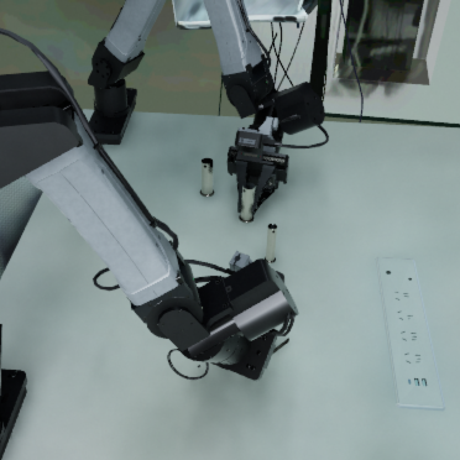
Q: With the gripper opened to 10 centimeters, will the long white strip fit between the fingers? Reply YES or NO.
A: YES.
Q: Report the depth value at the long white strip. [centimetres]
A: 87.4 centimeters.
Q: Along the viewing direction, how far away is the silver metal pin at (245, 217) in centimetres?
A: 112.3 centimeters.
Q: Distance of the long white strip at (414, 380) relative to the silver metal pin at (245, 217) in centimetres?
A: 40.2 centimeters.
